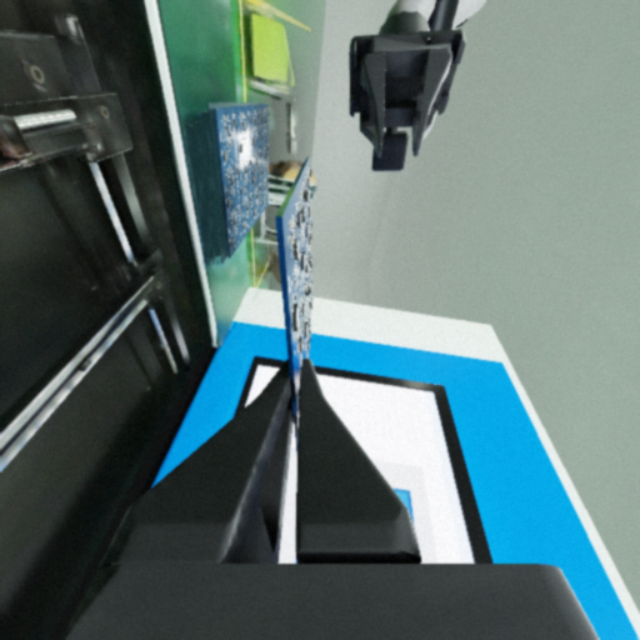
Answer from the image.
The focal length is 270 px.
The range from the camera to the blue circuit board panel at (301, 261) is 0.130 m.
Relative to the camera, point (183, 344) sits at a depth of 0.441 m.
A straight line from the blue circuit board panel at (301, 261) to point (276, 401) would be 0.072 m long.
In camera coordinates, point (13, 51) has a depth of 0.153 m.
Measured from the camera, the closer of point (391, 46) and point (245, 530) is point (245, 530).
